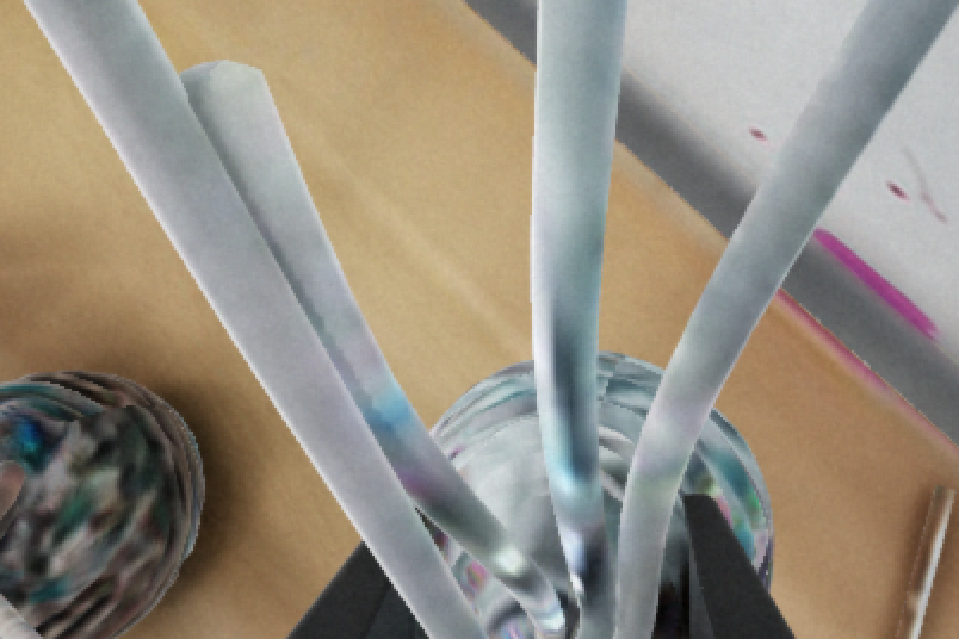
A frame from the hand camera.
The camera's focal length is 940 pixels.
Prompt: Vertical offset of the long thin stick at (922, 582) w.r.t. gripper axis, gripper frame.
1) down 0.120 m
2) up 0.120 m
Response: 1) down 0.120 m

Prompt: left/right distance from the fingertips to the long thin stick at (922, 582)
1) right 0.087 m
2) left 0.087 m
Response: 1) right 0.087 m

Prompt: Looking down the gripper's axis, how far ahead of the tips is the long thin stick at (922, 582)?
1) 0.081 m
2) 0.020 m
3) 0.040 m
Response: 1) 0.081 m

